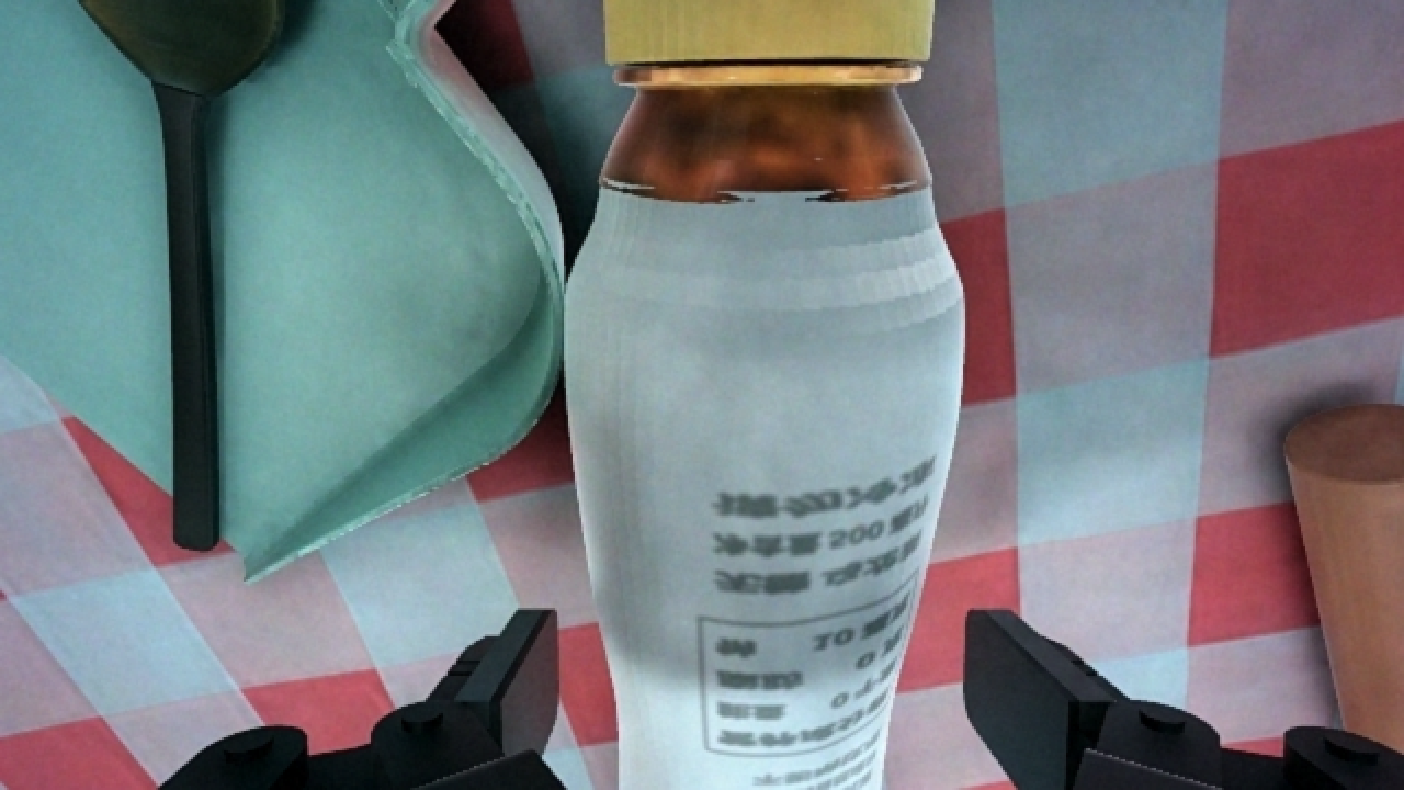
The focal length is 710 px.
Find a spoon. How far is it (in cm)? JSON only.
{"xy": [205, 47], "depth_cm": 11.8}
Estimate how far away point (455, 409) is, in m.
0.142
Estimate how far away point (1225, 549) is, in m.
0.166
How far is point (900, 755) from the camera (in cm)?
19.2
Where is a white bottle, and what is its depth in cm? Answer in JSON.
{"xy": [698, 321], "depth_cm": 8.2}
